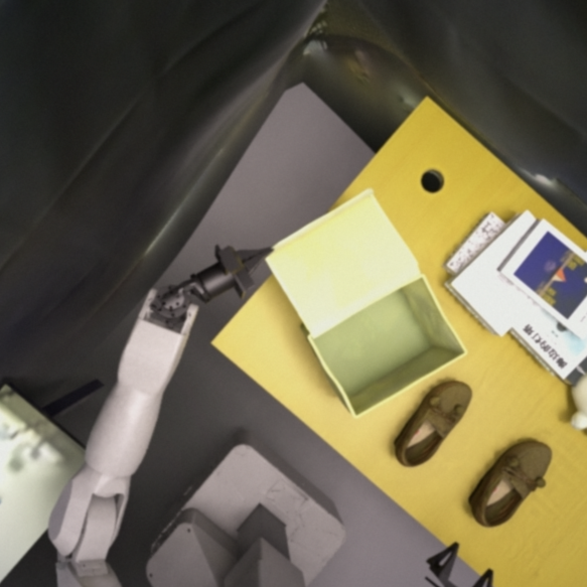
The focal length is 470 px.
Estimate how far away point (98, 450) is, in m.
0.828
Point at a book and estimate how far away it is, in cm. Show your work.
Pixel: (539, 275)
Endpoints: (538, 304), (582, 250)
Size in the image = sqrt((582 - 538)^2 + (304 - 250)^2) = 70 px
Actual size ≈ 15.4 cm
Distance from the camera = focal length * actual size / size in the image = 470 * 15.4 / 70 = 103.4 cm
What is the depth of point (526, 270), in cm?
103.6
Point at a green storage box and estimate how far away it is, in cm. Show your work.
Pixel: (352, 288)
Endpoints: (314, 220), (410, 387)
Size in the image = sqrt((410 - 314)^2 + (387 - 220)^2) = 193 px
Actual size ≈ 39.5 cm
Distance from the camera = focal length * actual size / size in the image = 470 * 39.5 / 193 = 96.2 cm
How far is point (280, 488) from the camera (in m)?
1.615
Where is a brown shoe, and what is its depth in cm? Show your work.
Pixel: (492, 510)
Endpoints: (473, 516), (548, 446)
Size in the image = sqrt((548 - 473)^2 + (516 - 446)^2) = 103 px
Actual size ≈ 23.4 cm
Distance from the camera = focal length * actual size / size in the image = 470 * 23.4 / 103 = 106.8 cm
